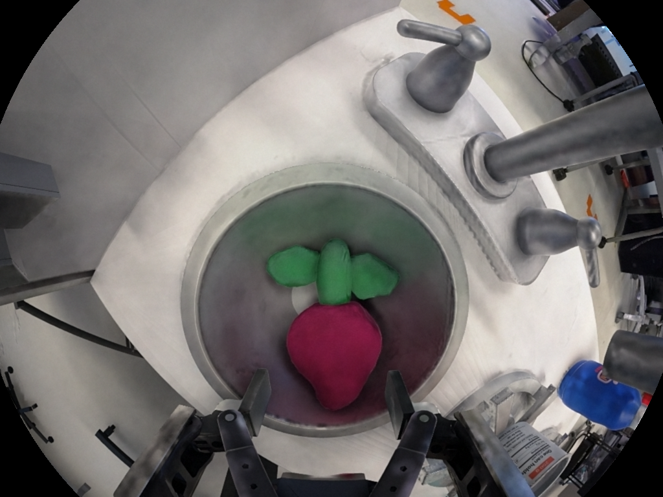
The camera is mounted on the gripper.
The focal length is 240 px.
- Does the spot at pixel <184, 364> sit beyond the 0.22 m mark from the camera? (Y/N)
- N.
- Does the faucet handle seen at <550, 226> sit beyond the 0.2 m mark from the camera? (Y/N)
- N.
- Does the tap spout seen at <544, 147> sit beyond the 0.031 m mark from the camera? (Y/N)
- Y.
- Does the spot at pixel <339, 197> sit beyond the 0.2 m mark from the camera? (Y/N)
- N.
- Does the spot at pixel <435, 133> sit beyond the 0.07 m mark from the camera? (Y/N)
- Y.
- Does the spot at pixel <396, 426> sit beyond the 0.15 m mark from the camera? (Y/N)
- N.
